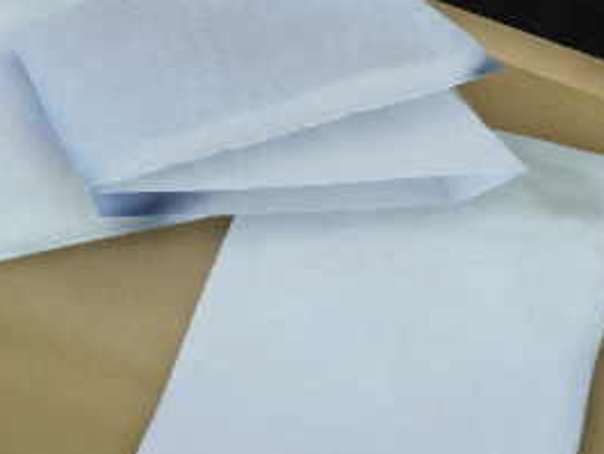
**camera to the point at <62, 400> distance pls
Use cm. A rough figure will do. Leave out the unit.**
59

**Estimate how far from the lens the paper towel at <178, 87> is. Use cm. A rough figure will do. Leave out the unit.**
63

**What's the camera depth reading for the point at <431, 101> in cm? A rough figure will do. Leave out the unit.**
63

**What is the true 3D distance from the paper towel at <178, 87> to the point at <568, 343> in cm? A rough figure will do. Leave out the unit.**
13

